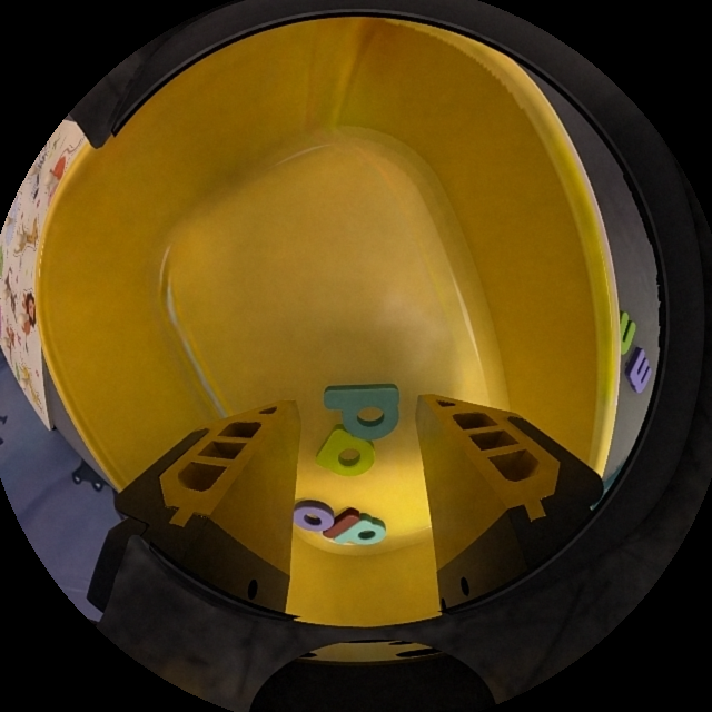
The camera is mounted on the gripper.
- Looking at this photo, what's the depth of the surface at (x=313, y=88) in centimeters?
- Depth: 4.7 centimetres.
- Where along the depth axis is the surface at (x=307, y=563), counting from the camera in centimeters?
- Close to 11.9 centimetres.
- Compute the depth of the surface at (x=475, y=256) in camera coordinates. In centimeters, please.
- It's about 8.2 centimetres away.
- Distance of the surface at (x=313, y=88) relative to the surface at (x=405, y=125) in centimeters?
- Roughly 3.3 centimetres.
